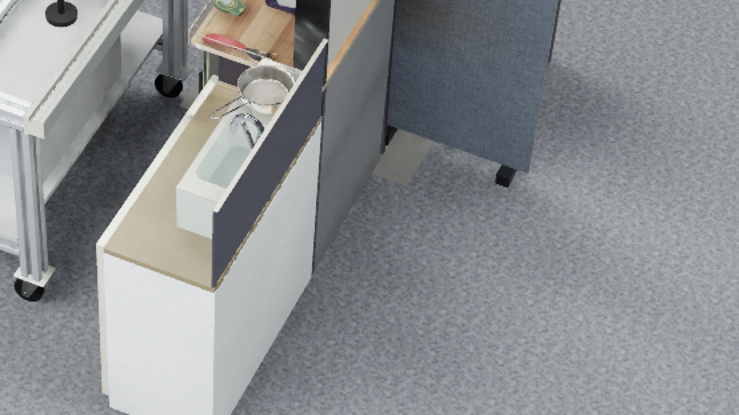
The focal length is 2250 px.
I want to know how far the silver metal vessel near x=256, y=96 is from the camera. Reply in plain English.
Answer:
The camera sees the silver metal vessel near x=256, y=96 at a depth of 3.85 meters.
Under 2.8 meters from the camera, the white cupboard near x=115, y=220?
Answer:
no
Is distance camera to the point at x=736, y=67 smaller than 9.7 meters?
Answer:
yes
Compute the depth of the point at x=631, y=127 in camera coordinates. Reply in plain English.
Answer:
In this image, the depth of the point at x=631, y=127 is roughly 4.61 meters.
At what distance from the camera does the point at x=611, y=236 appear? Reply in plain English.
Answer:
The distance between the lens and the point at x=611, y=236 is 4.40 meters.
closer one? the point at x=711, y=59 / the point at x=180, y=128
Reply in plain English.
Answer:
Comparing the point at x=711, y=59 with the point at x=180, y=128, the nearer to the camera is the point at x=180, y=128.
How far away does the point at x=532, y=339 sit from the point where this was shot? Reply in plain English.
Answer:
The range from the camera to the point at x=532, y=339 is 4.21 meters.
